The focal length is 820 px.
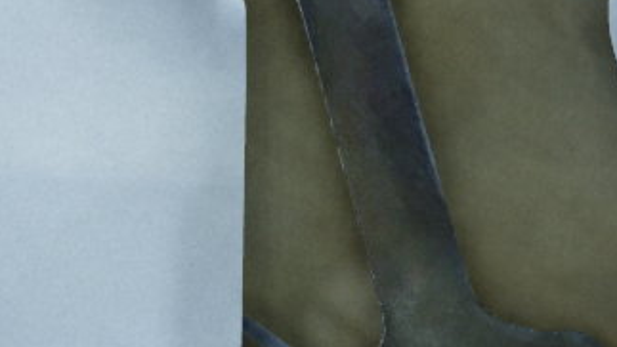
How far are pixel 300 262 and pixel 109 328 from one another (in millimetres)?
61

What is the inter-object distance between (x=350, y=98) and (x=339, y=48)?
14 millimetres

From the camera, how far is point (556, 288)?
237 millimetres

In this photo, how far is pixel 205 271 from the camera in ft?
0.628

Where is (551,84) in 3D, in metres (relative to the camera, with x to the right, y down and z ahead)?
(0.065, -0.024, 0.238)

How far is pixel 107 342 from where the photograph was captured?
0.187 metres

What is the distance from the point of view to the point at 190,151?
0.635 feet

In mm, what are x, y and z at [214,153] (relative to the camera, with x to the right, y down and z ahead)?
(-22, -5, 194)

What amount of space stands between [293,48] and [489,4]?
0.180 ft

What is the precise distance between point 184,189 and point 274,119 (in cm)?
4.3

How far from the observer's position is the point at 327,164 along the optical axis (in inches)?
9.02

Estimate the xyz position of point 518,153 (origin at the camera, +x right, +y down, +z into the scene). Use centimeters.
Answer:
(5.7, -0.5, 23.7)

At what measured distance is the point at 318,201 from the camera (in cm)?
22.8

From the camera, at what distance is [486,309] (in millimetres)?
234

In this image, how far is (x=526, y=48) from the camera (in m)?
0.238

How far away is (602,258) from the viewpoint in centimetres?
23.9

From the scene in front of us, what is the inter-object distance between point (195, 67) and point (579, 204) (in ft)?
0.379

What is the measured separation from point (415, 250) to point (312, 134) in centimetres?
4.3
